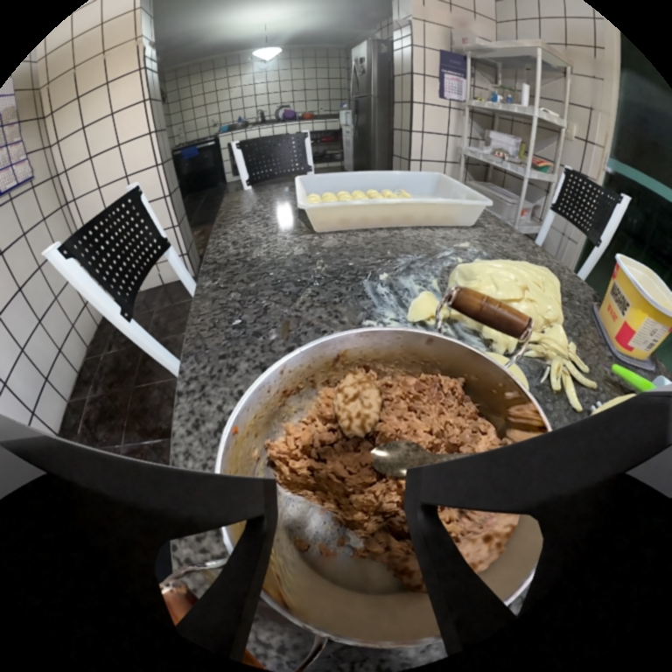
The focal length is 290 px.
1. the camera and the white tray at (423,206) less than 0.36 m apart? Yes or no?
No
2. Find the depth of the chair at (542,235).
Approx. 0.855 m
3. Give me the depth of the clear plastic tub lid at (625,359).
Approx. 0.250 m
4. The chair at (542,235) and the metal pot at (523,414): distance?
Approx. 1.063 m
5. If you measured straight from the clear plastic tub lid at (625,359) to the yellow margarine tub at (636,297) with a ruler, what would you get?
Approx. 0.088 m
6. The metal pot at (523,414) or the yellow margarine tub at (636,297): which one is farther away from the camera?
The yellow margarine tub
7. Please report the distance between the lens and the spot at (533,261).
Approx. 0.433 m
